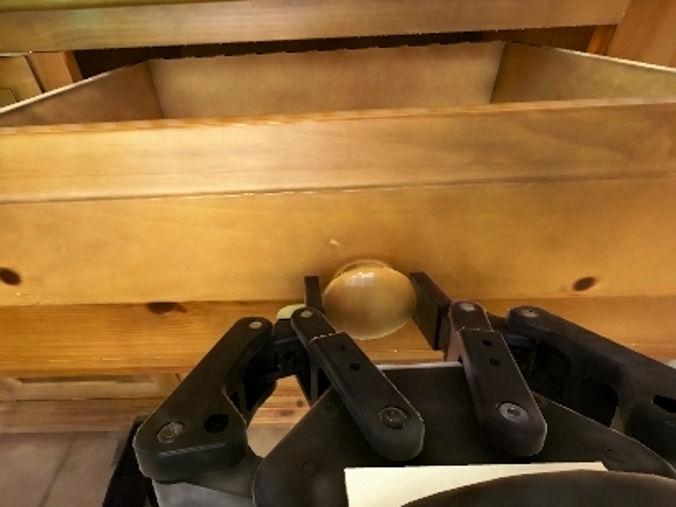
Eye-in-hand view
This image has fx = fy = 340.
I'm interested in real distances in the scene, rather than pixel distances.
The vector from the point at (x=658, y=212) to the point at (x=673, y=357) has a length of 13.8 centimetres.
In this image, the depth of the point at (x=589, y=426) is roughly 8.0 centimetres.
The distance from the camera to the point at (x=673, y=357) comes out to 23.9 centimetres.
